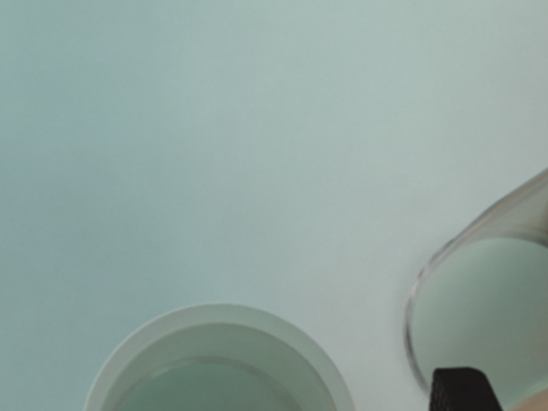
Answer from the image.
**What is the depth value of pixel 467,409? Report lengths in inches.**
Measured from the camera, pixel 467,409 is 6.1 in away.

**I need to know: is pixel 452,395 over 4 in from the camera? (Y/N)**
Y.

**How far does the camera sit from pixel 442,374? Report lengths in inches.**
The z-distance from the camera to pixel 442,374 is 6.3 in.

**Please report the distance between the lens and pixel 467,385. Report lengths in inches.**
Along the camera's viewing axis, pixel 467,385 is 6.3 in out.

